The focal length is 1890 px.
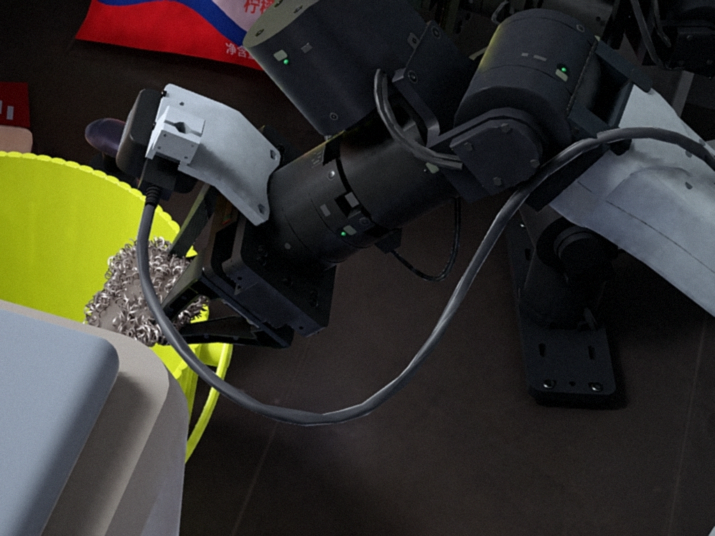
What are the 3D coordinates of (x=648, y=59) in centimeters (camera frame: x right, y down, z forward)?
(20.4, -14.6, 132.4)

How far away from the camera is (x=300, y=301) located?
37.29 inches

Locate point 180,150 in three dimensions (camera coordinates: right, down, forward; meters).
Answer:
(-0.085, -0.056, 0.904)

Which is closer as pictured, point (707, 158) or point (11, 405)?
point (11, 405)

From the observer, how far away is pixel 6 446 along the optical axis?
0.46 meters

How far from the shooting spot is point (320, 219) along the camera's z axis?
36.70 inches

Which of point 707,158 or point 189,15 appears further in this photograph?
point 189,15

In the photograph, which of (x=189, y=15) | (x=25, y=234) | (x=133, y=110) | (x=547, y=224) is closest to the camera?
(x=133, y=110)

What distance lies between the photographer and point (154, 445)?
49.0 cm

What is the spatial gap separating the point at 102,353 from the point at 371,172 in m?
0.43

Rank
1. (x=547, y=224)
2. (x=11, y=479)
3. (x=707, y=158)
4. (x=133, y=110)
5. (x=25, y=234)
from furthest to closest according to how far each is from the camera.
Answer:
(x=547, y=224) > (x=25, y=234) > (x=133, y=110) > (x=707, y=158) > (x=11, y=479)

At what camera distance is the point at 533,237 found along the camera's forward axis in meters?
1.45

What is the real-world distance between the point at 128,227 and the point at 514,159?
0.44m

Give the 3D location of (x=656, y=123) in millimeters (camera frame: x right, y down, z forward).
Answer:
(140, -68, 879)

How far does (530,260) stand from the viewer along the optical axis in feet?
5.19

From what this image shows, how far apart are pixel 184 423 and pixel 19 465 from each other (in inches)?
2.40

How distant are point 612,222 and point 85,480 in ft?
1.50

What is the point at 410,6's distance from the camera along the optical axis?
0.89 m

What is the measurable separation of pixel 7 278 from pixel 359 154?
0.45 metres

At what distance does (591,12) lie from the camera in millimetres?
1303

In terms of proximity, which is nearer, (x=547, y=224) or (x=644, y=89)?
(x=644, y=89)

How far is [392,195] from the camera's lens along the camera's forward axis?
35.94 inches

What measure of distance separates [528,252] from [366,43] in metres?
0.74
